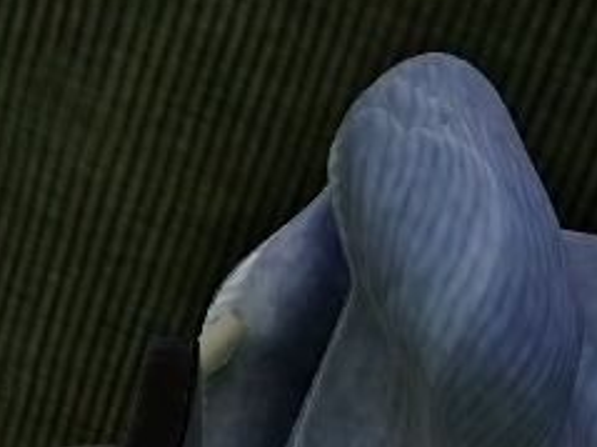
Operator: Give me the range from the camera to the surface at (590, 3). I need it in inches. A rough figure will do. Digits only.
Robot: 7
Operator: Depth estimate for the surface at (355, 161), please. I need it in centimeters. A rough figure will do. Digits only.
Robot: 15
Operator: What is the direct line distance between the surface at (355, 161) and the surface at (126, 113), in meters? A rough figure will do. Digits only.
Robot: 0.05
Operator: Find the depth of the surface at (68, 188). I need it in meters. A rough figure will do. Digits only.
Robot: 0.19
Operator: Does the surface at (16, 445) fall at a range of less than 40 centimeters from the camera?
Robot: Yes.
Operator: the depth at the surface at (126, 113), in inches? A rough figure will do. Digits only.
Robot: 7
